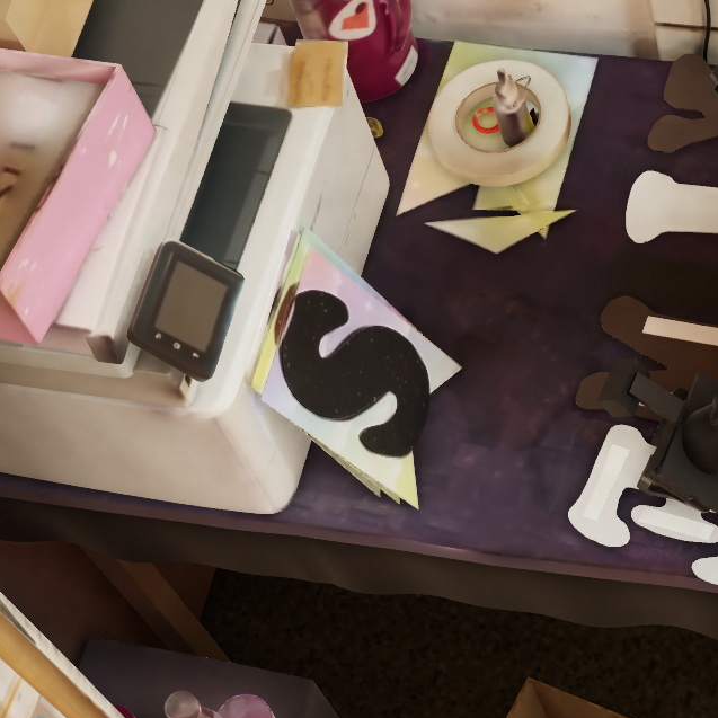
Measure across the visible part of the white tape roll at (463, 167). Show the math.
True size: about 13.8 cm
Edge pixels: (430, 141), (567, 104)
Apparent size = sqrt((567 - 430)^2 + (141 - 104)^2) = 142 px
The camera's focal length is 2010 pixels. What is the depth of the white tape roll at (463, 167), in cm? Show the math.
Distance = focal length * true size / apparent size = 2010 * 13.8 / 142 = 195.3 cm
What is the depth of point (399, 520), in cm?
180.6
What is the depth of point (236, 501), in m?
1.809
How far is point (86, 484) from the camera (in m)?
1.857
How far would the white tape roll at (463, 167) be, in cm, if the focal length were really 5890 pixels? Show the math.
Distance = focal length * true size / apparent size = 5890 * 13.8 / 142 = 572.4 cm
